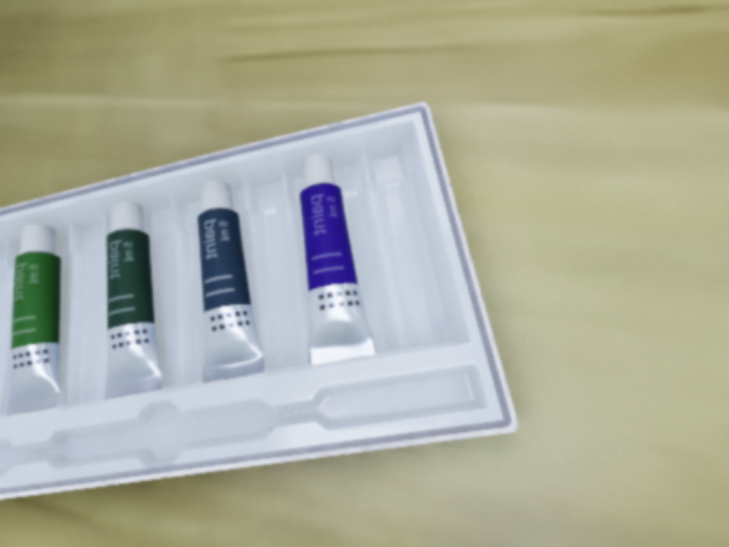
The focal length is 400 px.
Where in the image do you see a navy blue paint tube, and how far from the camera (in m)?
(228, 274), 0.118 m

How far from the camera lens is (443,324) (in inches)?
4.67

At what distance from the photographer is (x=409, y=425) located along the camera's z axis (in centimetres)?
10.1

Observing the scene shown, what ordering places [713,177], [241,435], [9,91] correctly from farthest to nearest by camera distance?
[9,91], [713,177], [241,435]

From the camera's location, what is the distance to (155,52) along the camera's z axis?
0.163 meters

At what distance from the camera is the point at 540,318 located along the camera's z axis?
0.121 meters

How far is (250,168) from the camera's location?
5.06 inches

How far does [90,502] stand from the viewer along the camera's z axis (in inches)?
4.62

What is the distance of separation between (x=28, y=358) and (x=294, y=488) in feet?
0.307

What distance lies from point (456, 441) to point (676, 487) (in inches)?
1.99

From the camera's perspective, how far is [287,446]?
0.333ft

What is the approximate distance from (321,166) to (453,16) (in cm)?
8.3

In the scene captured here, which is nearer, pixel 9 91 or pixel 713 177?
pixel 713 177

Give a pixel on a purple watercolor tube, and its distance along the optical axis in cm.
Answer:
(350,335), 11.5 cm

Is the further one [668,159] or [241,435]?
[668,159]

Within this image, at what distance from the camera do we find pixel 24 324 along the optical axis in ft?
0.392

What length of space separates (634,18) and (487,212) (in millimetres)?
86

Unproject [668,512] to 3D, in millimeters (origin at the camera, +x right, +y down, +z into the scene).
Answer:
(70, 56, 107)

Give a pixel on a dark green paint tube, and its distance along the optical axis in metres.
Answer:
[128, 291], 0.119 metres

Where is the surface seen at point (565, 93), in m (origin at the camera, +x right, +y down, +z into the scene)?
(0.064, -0.060, 0.139)
